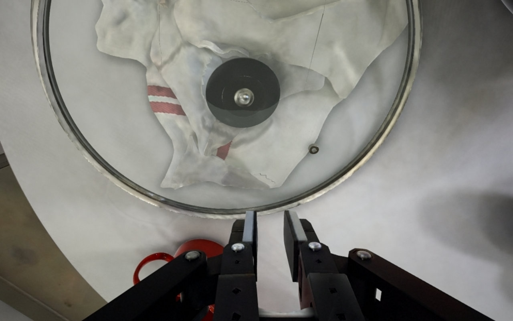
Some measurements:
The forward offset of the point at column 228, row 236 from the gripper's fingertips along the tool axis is 13.3 cm.
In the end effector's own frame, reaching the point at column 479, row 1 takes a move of 15.5 cm right, 14.6 cm up and 6.4 cm forward.
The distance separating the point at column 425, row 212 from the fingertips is 19.7 cm.
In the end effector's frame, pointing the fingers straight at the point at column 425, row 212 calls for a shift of 16.6 cm right and 3.7 cm down.
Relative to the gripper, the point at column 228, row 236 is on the left.
